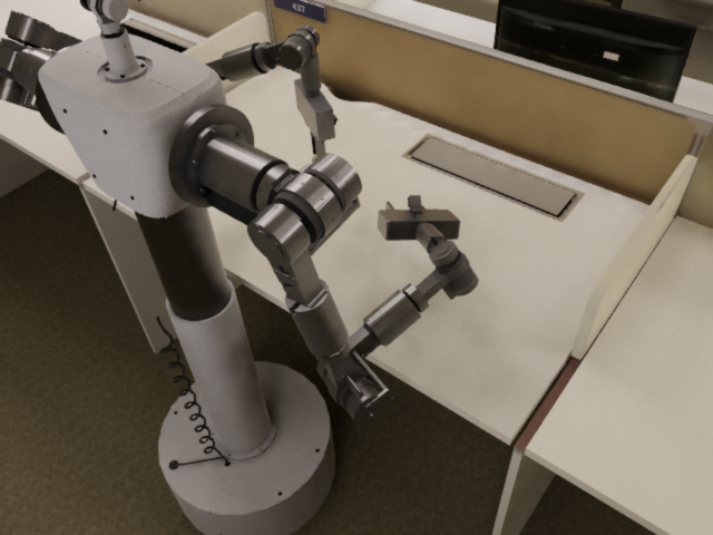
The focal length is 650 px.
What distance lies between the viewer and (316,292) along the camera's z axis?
1.034 meters

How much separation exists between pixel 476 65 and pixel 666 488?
117.0 centimetres

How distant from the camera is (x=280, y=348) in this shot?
8.198 feet

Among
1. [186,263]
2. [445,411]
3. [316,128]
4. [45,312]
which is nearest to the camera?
[186,263]

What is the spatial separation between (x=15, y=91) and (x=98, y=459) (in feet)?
4.427

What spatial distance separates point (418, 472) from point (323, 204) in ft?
4.652

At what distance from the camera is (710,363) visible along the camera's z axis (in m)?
1.361

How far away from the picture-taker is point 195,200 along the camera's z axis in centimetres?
108.5

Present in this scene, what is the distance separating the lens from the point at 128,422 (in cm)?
230.2

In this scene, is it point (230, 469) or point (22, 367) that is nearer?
point (230, 469)

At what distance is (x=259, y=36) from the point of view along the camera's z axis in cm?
220.1

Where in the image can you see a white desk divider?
[617,279]

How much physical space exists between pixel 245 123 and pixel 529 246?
2.724ft

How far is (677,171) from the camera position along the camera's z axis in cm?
148.4

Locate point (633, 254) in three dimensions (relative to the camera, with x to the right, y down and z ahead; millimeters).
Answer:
(569, -26, 1342)

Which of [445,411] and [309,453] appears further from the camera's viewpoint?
[445,411]

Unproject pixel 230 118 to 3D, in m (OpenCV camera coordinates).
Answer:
(-0.207, -0.244, 1.070)

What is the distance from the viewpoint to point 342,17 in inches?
79.11
